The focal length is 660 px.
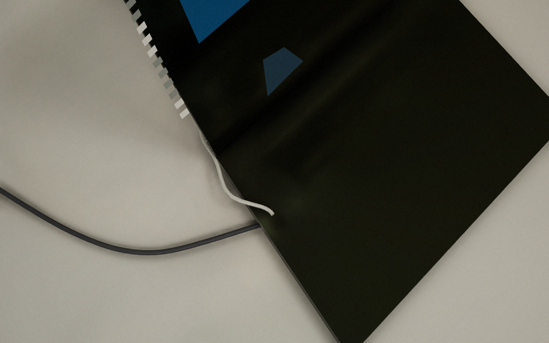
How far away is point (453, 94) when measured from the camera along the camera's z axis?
2.292ft

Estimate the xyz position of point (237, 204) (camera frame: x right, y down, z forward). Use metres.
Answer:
(-0.038, 0.034, 0.672)

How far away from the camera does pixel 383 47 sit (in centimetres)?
72.3

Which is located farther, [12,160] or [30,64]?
[30,64]

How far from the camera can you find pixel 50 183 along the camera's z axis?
684 mm

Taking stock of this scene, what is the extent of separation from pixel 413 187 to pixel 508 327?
16.0 cm

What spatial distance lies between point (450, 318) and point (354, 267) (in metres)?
0.103

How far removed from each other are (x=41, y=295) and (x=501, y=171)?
47.3 cm

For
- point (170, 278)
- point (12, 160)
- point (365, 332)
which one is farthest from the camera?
point (12, 160)

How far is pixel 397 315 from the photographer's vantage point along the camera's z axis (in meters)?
0.626

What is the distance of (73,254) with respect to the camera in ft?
2.146

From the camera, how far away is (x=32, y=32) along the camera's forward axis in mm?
758

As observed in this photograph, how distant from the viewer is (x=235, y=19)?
612 millimetres

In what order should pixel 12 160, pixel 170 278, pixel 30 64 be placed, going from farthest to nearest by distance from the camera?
pixel 30 64 > pixel 12 160 > pixel 170 278

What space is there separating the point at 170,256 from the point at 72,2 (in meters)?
0.337

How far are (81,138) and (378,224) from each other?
327 mm

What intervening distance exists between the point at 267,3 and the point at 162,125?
0.179 metres

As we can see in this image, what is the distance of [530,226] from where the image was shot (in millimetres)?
658

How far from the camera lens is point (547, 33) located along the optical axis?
74.6cm

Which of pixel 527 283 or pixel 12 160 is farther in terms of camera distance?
pixel 12 160

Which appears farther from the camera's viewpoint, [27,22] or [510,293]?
[27,22]

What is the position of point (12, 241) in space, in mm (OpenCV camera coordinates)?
(-264, 70, 660)

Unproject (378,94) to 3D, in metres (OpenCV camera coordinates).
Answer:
(0.111, -0.083, 0.700)
